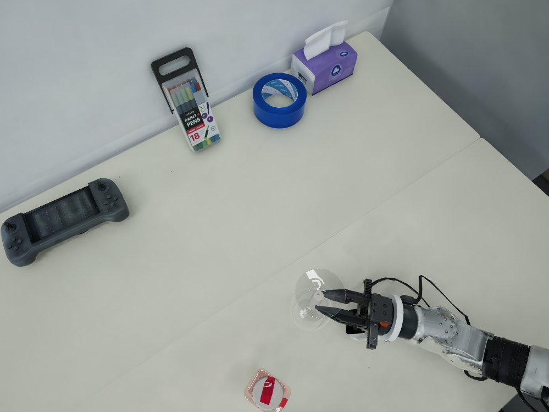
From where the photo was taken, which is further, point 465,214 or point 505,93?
point 505,93

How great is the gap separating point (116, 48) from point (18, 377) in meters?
0.563

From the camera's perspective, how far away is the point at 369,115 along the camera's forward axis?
875 millimetres

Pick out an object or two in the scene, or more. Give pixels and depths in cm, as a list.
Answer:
- clear wine glass (310, 301): 51.1 cm
- marker pen case (199, 108): 75.0 cm
- white bottle cap (262, 395): 47.7 cm
- purple tissue pack (320, 50): 85.2 cm
- blue tape roll (279, 114): 80.9 cm
- dark gray game controller (104, 204): 69.2 cm

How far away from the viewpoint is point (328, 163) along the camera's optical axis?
81.7cm

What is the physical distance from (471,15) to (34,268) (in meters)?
1.023

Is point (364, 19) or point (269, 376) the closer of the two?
point (269, 376)

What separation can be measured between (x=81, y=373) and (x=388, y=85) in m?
0.873

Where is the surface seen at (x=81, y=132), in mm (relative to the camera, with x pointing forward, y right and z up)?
(714, -363, 139)

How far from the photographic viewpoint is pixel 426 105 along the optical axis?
0.894 m

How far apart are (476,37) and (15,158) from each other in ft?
3.161

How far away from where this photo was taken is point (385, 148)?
2.751 ft

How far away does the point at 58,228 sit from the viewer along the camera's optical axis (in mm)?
676

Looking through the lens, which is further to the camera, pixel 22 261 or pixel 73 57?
pixel 22 261

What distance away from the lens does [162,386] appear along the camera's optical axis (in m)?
0.624

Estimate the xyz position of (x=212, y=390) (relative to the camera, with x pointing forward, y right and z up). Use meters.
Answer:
(0.624, -0.102, -0.304)

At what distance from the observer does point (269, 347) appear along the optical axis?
0.655m

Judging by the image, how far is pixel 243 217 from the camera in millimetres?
757
